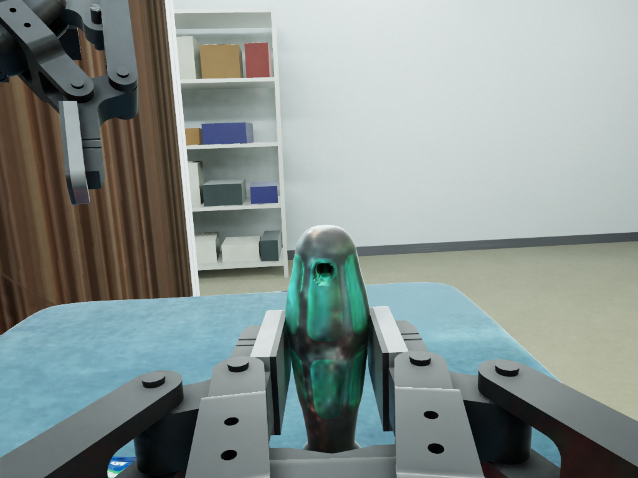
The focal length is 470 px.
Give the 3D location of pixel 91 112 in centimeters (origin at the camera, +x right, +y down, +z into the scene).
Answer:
(-9.4, -5.2, 19.5)

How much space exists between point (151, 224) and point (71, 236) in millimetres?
190

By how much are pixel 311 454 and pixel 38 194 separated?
3.676 feet

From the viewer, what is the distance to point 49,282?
1054 mm

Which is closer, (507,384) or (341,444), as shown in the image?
(507,384)

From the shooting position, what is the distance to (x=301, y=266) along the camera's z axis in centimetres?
13.8

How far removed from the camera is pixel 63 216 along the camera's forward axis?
1.05 meters

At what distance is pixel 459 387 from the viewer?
0.11 m

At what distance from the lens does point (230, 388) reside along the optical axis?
0.334 feet

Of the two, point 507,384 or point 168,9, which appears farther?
point 168,9

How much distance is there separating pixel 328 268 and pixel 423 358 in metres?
0.04

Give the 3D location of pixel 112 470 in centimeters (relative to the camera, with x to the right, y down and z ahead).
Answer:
(-12.6, 14.1, 28.8)

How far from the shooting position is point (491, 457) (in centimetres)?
10.3

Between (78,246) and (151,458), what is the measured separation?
1113 mm

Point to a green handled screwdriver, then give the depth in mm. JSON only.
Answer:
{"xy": [325, 319], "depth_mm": 136}

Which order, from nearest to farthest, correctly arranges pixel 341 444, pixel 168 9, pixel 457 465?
pixel 457 465 < pixel 341 444 < pixel 168 9

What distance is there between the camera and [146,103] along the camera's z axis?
1.15 m

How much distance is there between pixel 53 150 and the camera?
1025mm
